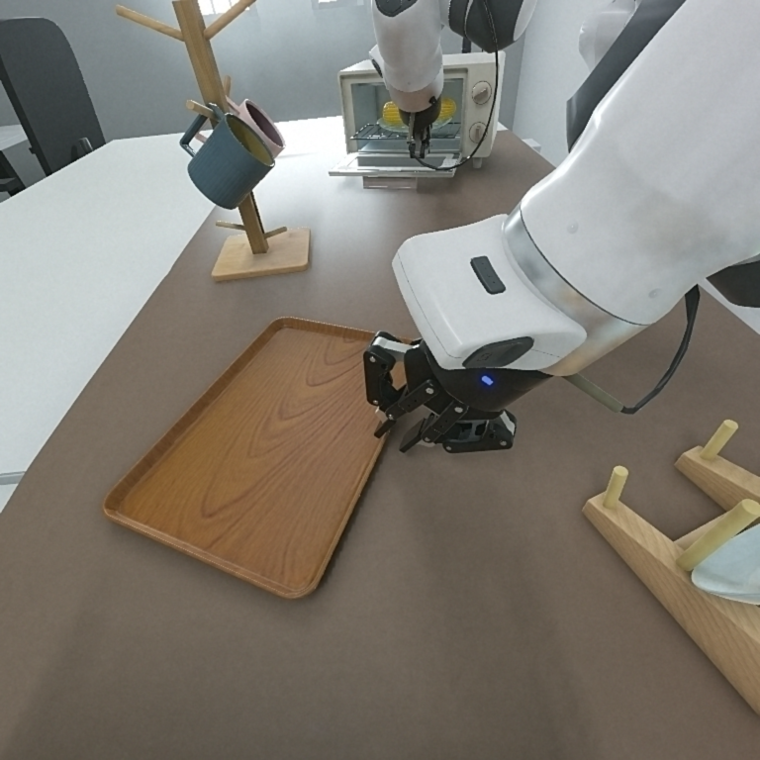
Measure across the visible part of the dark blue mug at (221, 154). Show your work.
True size ≈ 11.5 cm
Edges: (194, 184), (249, 125)
Size in pixels = sqrt((249 - 194)^2 + (184 - 125)^2) = 81 px
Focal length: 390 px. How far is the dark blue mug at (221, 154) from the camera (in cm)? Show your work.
Distance = focal length * true size / size in pixels = 390 * 11.5 / 81 = 55.4 cm
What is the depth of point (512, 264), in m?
0.180
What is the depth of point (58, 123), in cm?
150.0
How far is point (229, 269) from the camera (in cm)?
65.1
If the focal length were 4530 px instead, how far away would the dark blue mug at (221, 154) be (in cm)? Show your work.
Distance = focal length * true size / size in pixels = 4530 * 11.5 / 81 = 643.1 cm
